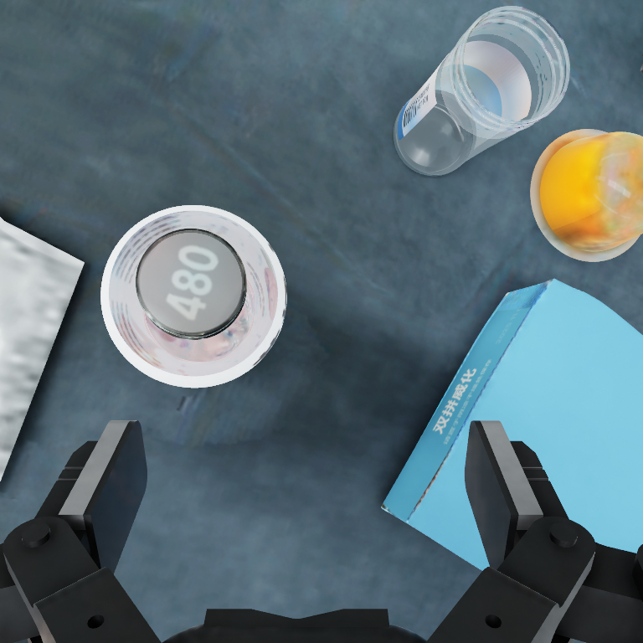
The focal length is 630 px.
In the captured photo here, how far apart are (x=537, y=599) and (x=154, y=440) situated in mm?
306

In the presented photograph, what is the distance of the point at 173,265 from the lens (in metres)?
0.172

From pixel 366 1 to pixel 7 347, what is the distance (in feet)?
0.983

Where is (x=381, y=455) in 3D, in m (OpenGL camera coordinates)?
(0.038, -0.085, -0.400)

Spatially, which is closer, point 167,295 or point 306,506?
point 167,295

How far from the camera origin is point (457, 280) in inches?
16.19

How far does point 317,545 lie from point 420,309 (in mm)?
162

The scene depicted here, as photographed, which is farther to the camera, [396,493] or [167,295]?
[396,493]

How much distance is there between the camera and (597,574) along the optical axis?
11.9cm

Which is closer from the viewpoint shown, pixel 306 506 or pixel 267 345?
pixel 267 345

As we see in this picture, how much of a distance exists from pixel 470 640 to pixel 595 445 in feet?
1.019

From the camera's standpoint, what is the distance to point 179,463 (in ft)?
1.238

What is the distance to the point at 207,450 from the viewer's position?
1.248ft

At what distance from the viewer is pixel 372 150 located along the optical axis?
402 millimetres

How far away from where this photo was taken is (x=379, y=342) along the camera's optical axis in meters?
0.401

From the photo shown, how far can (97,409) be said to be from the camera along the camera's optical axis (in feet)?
1.211

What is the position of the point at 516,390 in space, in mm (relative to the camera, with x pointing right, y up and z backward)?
(112, -40, -362)

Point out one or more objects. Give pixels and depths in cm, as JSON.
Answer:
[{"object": "orange jelly", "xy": [587, 171], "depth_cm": 38.5}, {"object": "clear jar", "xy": [494, 58], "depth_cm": 34.1}]
